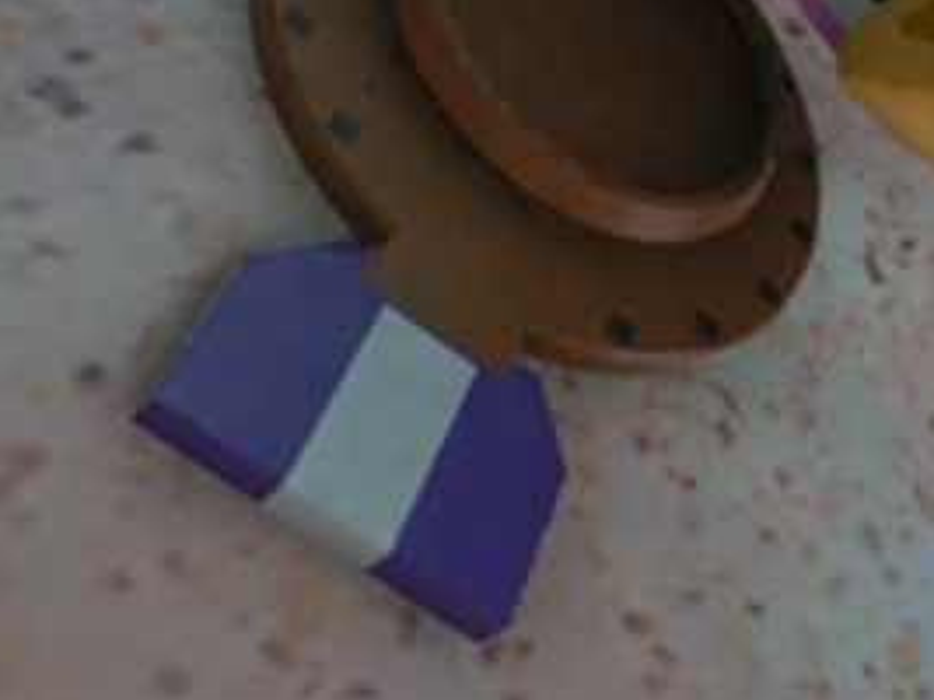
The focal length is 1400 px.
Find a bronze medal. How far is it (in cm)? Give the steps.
Pixel: (508, 12)
Edge pixels: (259, 69), (711, 360)
Apparent span = √((711 - 259)² + (360 - 69)²) = 538 px
Real span ≈ 5.3 cm
Distance = focal length × real span / apparent span = 1400 × 5.3 / 538 = 13.8 cm
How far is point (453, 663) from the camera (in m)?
0.115
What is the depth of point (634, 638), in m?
0.127
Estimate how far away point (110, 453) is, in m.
0.107
